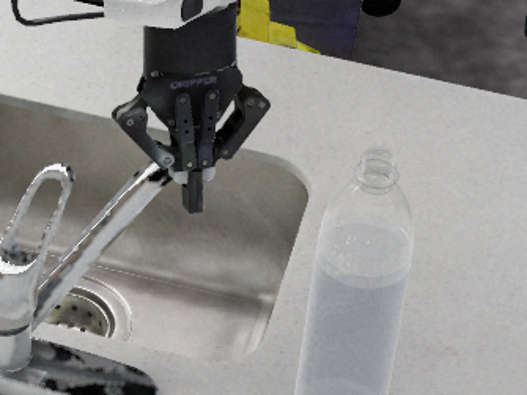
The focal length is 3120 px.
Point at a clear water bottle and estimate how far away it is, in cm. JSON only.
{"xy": [350, 269], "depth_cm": 231.5}
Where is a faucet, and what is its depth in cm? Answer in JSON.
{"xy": [10, 348], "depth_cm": 245.7}
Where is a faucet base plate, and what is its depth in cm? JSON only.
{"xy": [47, 384], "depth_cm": 246.7}
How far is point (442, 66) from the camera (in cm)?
421.4
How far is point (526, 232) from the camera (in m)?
2.670
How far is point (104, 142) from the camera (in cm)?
277.6
